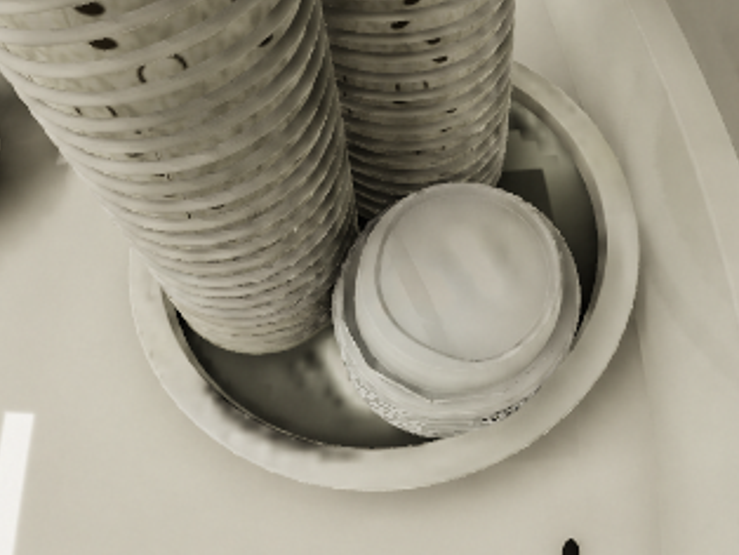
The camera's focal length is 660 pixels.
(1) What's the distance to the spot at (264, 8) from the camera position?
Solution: Approx. 0.135 m.
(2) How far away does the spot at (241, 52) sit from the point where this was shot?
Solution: Approx. 0.132 m.
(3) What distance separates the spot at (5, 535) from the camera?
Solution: Approx. 0.270 m.
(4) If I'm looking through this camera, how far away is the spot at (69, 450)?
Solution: Approx. 0.288 m.
